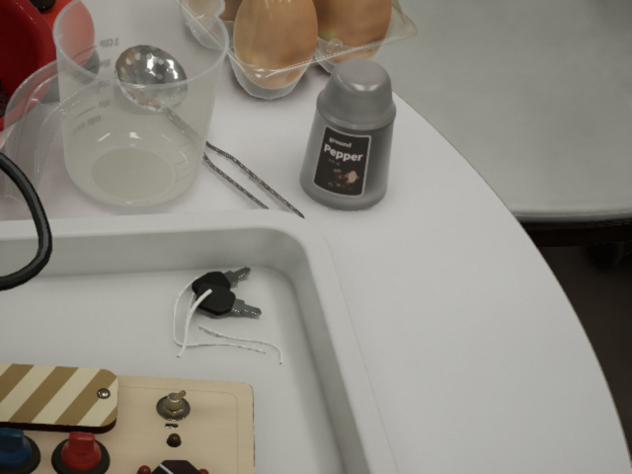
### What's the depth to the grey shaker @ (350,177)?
roughly 35.7 inches

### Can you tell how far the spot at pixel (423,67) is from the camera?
roughly 64.7 inches

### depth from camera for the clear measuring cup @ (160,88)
roughly 32.9 inches

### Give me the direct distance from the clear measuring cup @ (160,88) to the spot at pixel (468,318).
roughly 7.1 inches

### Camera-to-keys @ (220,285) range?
roughly 33.7 inches

